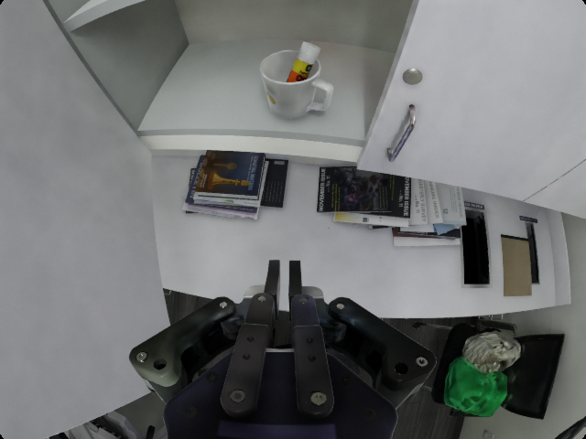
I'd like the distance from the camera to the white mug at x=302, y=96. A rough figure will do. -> 35 centimeters
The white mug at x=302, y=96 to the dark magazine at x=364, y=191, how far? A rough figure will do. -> 61 centimeters
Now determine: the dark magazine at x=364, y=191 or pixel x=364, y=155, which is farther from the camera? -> The dark magazine at x=364, y=191
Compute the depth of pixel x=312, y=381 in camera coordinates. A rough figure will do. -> 7 centimeters
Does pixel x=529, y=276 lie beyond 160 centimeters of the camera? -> No
